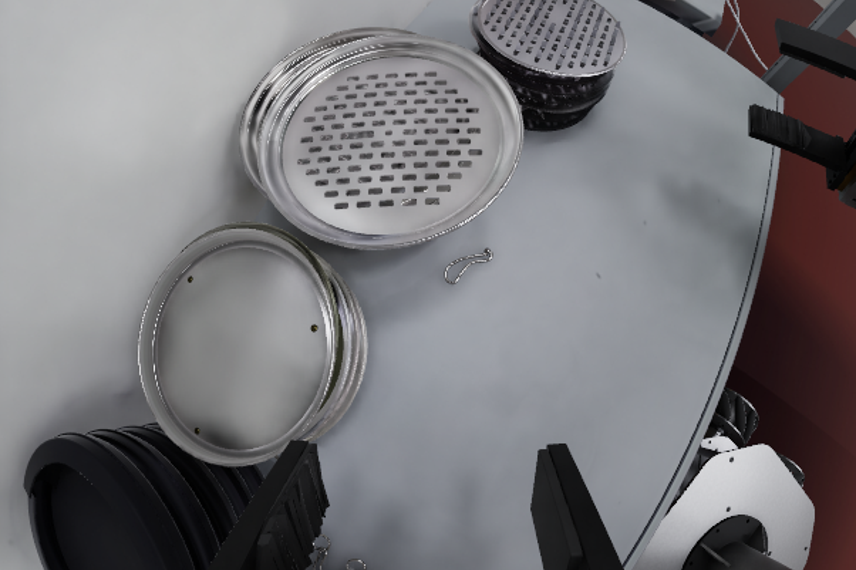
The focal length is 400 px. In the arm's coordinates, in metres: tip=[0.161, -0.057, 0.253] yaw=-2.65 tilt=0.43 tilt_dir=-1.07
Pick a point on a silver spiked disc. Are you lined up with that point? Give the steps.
Silver spiked disc: at (590, 37)
Spot straight below the gripper: (442, 424)
Gap right in the image ≈ 0.113 m
Gap up in the image ≈ 0.288 m
Image right, in the arm's axes = (cos(yaw), sin(yaw)) = (cos(-2.65), sin(-2.65)) = (-0.882, -0.472)
Image up, in the arm's axes = (-sin(yaw), cos(yaw)) = (0.472, -0.882)
Move = gap right · image right + gap up · image up = 0.113 · (-0.882, -0.472) + 0.288 · (0.472, -0.882) = (0.036, -0.307) m
Goal = tip + move = (0.161, -0.057) + (0.036, -0.307) = (0.197, -0.364) m
Length of the move = √(0.036² + (-0.307)²) = 0.309 m
Lined up (within 0.02 m)? 0.309 ≥ 0.02, so no
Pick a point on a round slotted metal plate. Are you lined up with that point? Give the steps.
Round slotted metal plate: at (467, 196)
Spot straight below the gripper: (442, 424)
Gap right in the image ≈ 0.015 m
Gap up in the image ≈ 0.130 m
Image right, in the arm's axes = (cos(yaw), sin(yaw)) = (cos(-2.65), sin(-2.65)) = (-0.882, -0.472)
Image up, in the arm's axes = (-sin(yaw), cos(yaw)) = (0.472, -0.882)
Move = gap right · image right + gap up · image up = 0.015 · (-0.882, -0.472) + 0.130 · (0.472, -0.882) = (0.048, -0.122) m
Goal = tip + move = (0.161, -0.057) + (0.048, -0.122) = (0.209, -0.179) m
Length of the move = √(0.048² + (-0.122)²) = 0.131 m
Lined up (within 0.02 m)? 0.131 ≥ 0.02, so no
